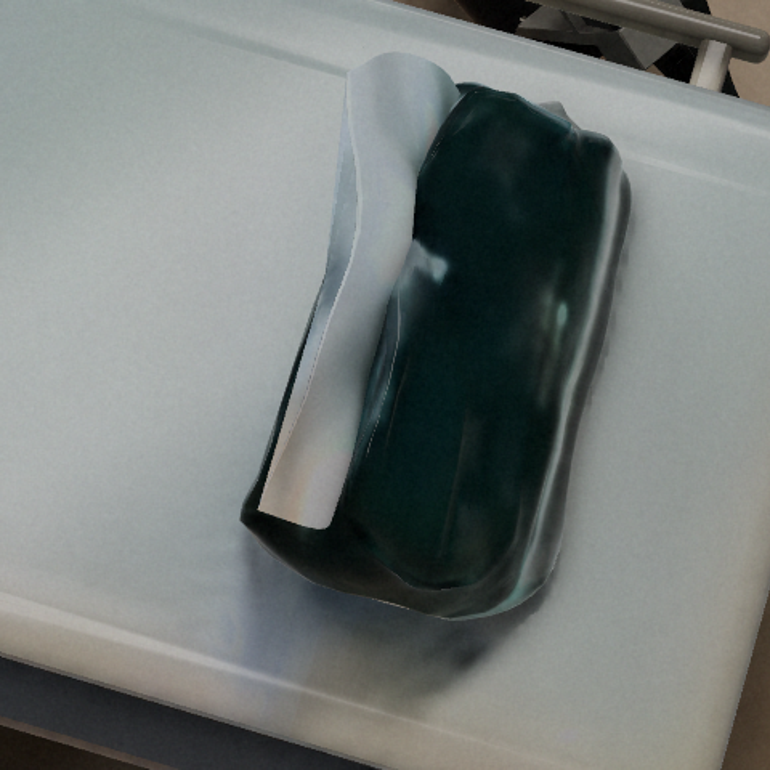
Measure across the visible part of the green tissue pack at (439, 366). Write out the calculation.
Real span ≈ 16.3 cm
Endpoints: (383, 601), (506, 91)
Apparent span = √((506 − 383)² + (601 − 91)²) = 525 px
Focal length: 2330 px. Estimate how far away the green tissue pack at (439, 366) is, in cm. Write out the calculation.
Depth = focal length × real span / apparent span = 2330 × 16.3 / 525 = 72.3 cm
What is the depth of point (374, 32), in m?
0.811
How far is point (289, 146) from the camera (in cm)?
80.2
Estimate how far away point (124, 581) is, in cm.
77.2
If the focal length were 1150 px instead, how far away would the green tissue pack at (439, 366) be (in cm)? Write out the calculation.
Depth = focal length × real span / apparent span = 1150 × 16.3 / 525 = 35.7 cm
